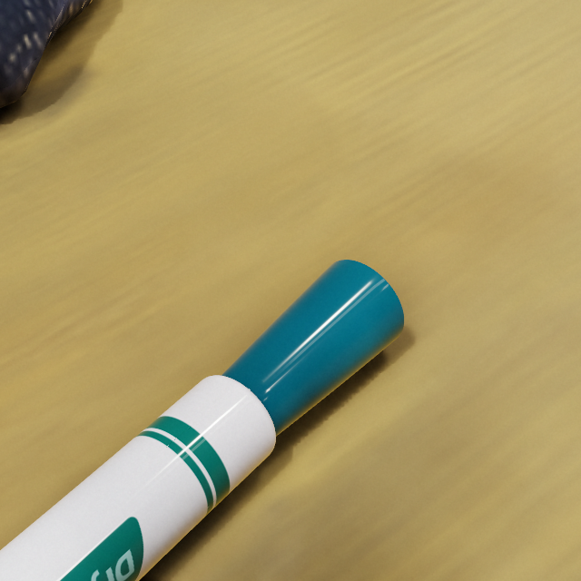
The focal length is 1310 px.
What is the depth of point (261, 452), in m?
0.214
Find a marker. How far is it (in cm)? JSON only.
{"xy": [176, 483], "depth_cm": 20.1}
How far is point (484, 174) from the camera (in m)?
0.284
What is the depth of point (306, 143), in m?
0.300
